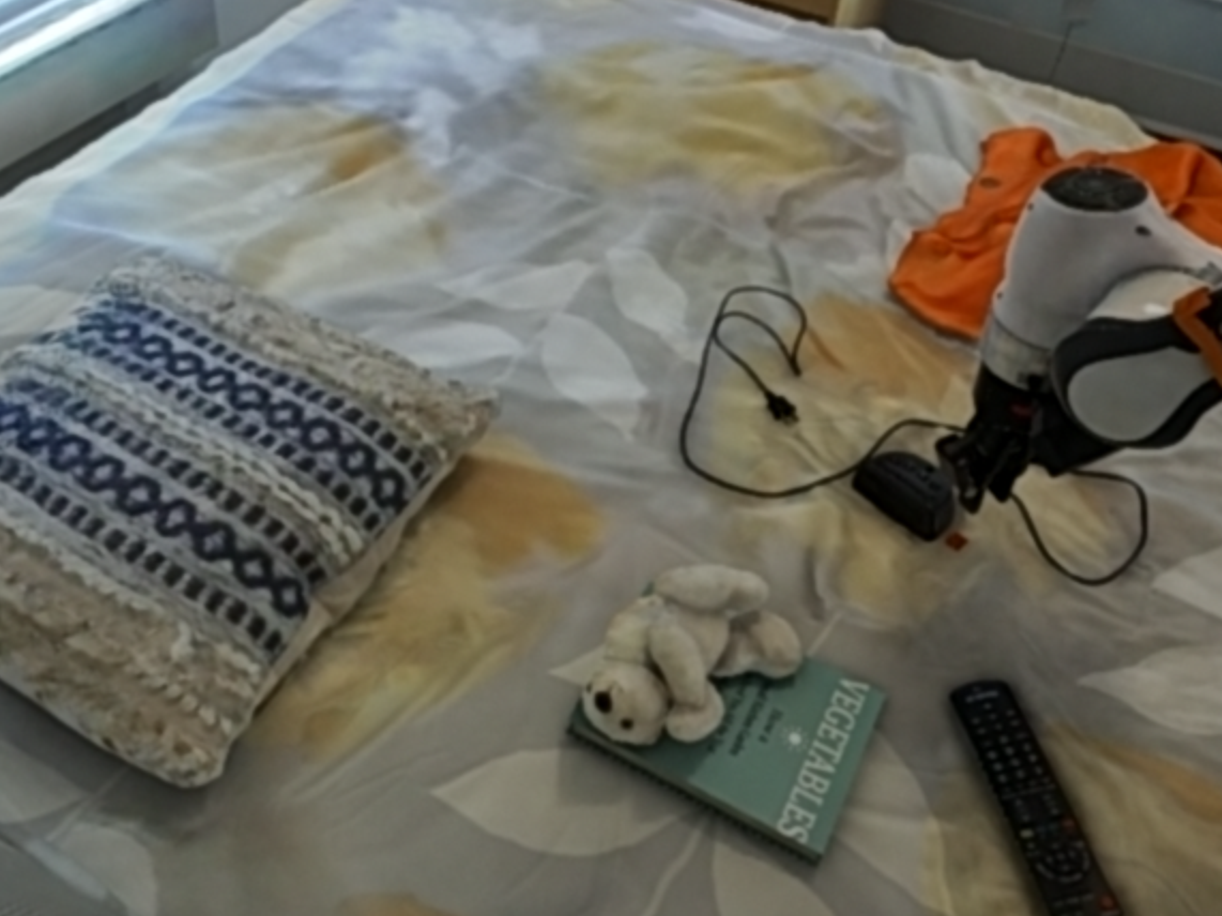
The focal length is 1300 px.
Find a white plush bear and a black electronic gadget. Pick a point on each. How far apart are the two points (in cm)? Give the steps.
White plush bear: at (666, 658), depth ≈ 101.5 cm
Black electronic gadget: at (902, 495), depth ≈ 126.2 cm
Difference across the image ≈ 27.9 cm
Depth difference = 126.2 − 101.5 = 24.7 cm
Distance = √(difference across the image² + depth difference²) = √(27.9² + 24.7²) = 37.3 cm
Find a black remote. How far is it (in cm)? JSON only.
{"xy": [1013, 786], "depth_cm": 103.4}
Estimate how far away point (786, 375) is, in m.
1.434
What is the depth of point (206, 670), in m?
1.049
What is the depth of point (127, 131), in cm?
184.1
